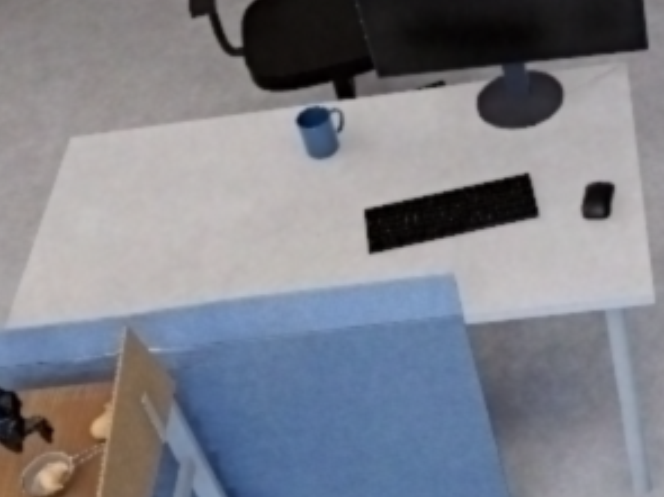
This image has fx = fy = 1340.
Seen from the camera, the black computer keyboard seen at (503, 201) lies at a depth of 2.77 meters.
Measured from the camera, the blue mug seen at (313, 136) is 2.98 meters away.
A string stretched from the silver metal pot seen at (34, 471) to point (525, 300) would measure 0.98 meters.
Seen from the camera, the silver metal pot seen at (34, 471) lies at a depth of 2.59 meters.
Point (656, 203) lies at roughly 3.69 meters from the camera.
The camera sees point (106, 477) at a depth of 2.34 meters.
